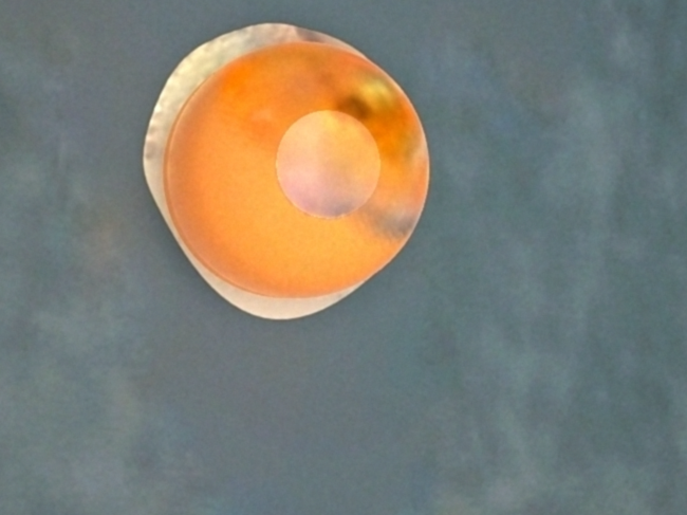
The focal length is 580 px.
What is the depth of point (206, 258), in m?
0.146
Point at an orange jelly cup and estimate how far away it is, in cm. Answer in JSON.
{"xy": [249, 112], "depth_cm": 12.1}
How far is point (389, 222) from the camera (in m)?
0.128
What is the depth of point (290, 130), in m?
0.119
